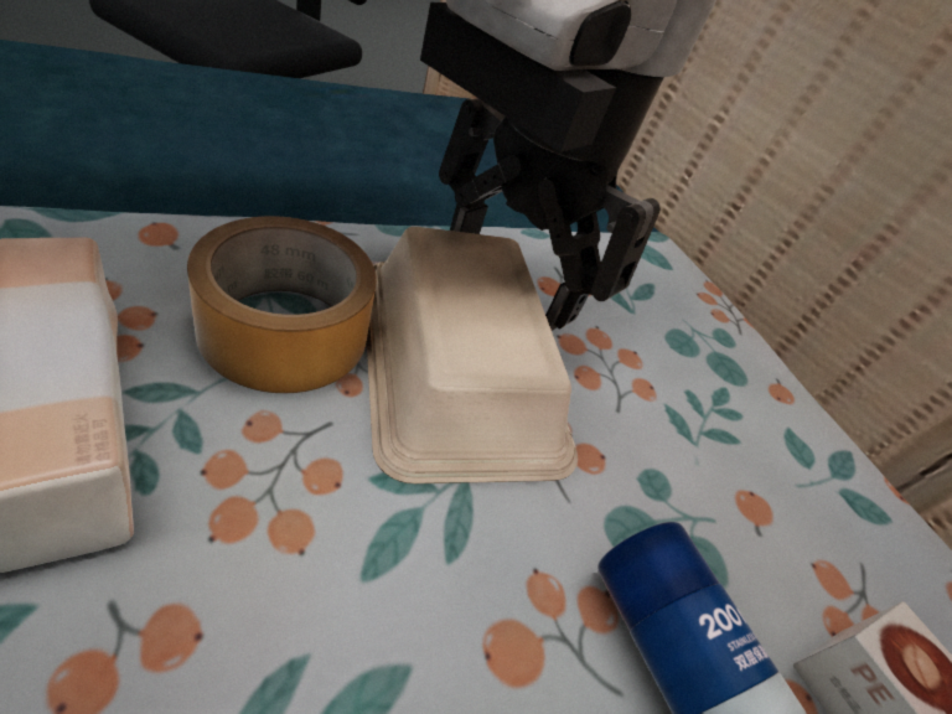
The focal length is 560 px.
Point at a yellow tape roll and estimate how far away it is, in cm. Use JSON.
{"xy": [286, 242], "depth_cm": 33.9}
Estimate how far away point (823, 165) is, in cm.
53.7
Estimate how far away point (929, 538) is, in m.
0.364
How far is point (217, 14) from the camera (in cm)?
133.4
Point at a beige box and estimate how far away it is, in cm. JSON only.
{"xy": [440, 330], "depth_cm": 30.4}
